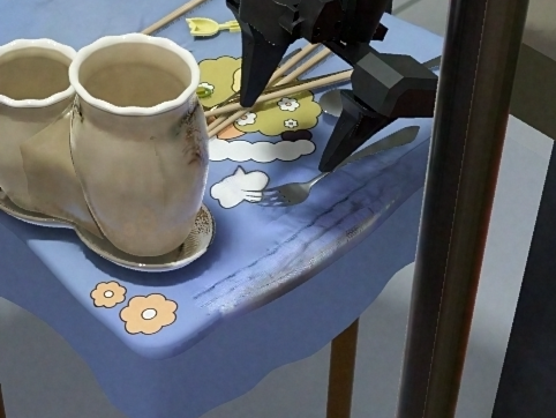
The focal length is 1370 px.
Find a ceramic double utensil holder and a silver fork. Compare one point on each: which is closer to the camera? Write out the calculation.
Ceramic double utensil holder: pixel (148, 174), depth ≈ 93.6 cm
Silver fork: pixel (302, 191), depth ≈ 109.3 cm
Compare the depths: 93.6 < 109.3
Closer to the camera: ceramic double utensil holder
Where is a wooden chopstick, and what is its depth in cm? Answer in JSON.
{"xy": [340, 75], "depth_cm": 118.6}
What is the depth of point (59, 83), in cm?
103.1
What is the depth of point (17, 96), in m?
1.037
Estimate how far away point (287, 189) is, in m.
1.092
